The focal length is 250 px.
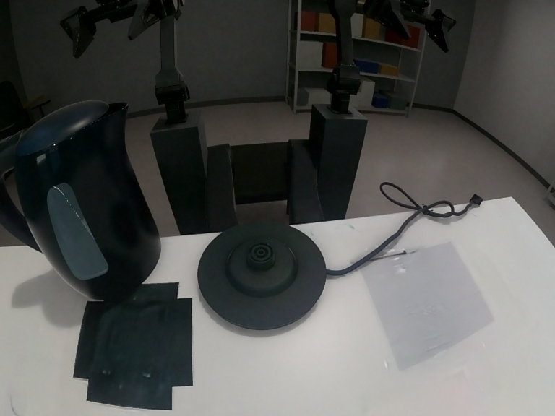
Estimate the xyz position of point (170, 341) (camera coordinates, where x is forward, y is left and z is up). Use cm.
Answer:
(22.4, 11.3, -14.1)

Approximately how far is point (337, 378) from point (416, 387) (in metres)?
0.088

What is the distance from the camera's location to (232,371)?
0.676 ft

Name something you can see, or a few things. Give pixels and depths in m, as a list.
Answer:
- black power cord (424, 209): 0.369 m
- black kettle (95, 221): 0.194 m

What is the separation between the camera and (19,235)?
0.643 feet

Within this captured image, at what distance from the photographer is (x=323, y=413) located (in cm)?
17.5

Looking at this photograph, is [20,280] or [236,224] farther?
[236,224]

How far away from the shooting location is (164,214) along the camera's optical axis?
4.769 ft

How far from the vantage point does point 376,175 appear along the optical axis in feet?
6.011

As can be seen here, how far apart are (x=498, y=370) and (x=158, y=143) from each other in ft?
2.788

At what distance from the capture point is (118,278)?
0.779 feet

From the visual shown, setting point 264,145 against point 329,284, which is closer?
point 329,284

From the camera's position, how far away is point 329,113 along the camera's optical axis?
28.43 inches

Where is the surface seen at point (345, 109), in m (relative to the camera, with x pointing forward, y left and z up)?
(0.704, -0.205, 0.300)

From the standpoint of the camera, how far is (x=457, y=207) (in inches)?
15.66

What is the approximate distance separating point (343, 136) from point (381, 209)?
0.954 meters

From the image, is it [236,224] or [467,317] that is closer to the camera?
[467,317]

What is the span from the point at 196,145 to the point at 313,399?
0.653 meters
